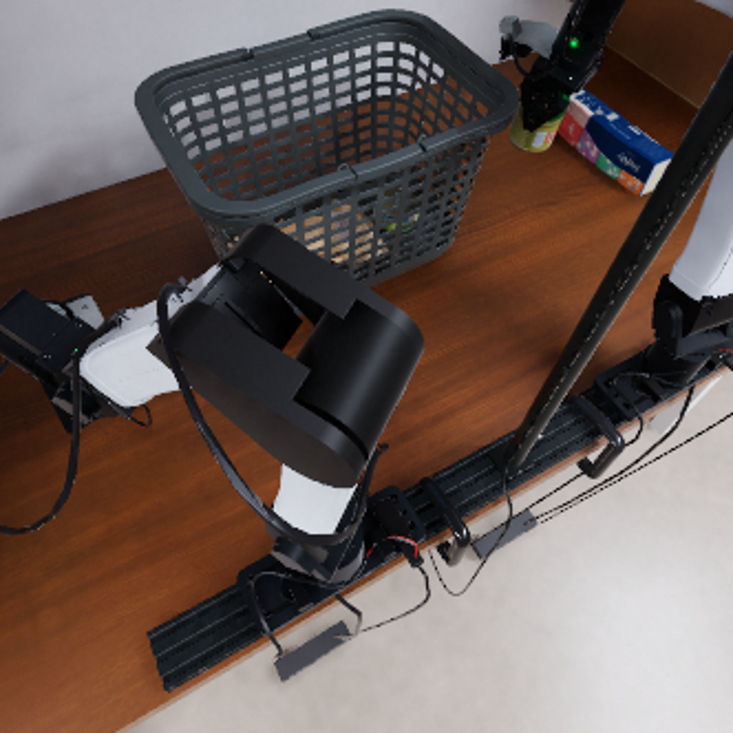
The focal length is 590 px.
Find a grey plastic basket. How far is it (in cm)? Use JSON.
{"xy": [213, 215], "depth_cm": 61.3}
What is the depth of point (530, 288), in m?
0.913
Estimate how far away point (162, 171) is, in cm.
106.3
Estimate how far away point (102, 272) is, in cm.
91.8
